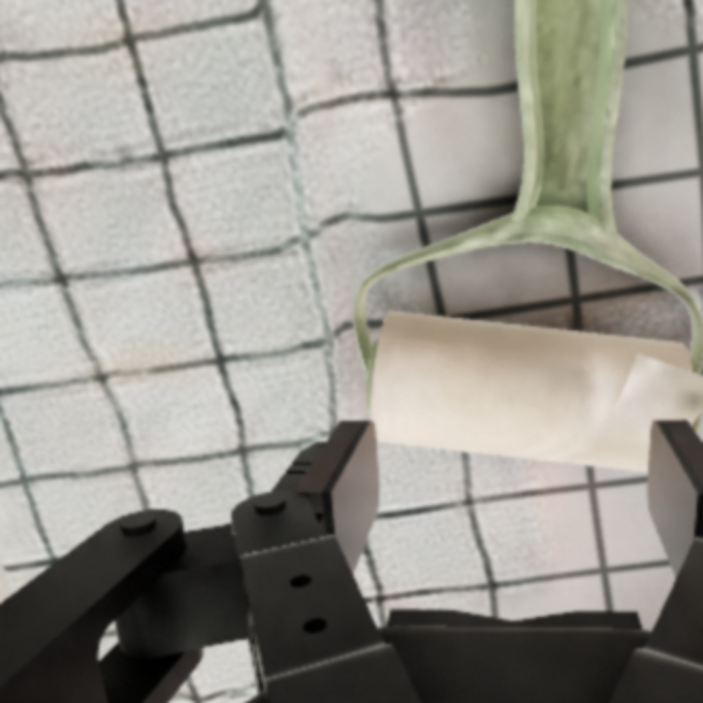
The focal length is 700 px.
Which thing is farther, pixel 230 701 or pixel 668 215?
pixel 230 701

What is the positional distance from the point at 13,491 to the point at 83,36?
179 millimetres

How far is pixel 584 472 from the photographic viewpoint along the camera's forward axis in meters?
0.26

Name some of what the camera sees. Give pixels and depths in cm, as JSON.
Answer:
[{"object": "lint roller", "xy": [533, 373], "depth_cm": 20.9}]

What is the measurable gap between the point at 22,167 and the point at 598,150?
201mm

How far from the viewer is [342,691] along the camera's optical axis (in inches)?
2.45

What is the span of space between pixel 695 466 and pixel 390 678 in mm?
78

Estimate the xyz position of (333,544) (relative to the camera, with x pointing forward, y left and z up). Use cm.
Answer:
(9.2, 0.2, -2.5)

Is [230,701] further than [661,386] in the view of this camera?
Yes

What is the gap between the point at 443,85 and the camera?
0.23 m

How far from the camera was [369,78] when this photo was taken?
239 mm

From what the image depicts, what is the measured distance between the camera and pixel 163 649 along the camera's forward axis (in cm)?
11.2

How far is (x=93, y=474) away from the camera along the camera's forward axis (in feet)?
1.00

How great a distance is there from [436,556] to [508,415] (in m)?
0.10

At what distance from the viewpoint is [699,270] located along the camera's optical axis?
9.00 inches

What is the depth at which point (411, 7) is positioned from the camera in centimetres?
23.0

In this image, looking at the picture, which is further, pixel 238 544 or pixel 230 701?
pixel 230 701

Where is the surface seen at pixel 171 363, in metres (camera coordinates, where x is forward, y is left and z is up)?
(0.284, 0.065, -0.005)
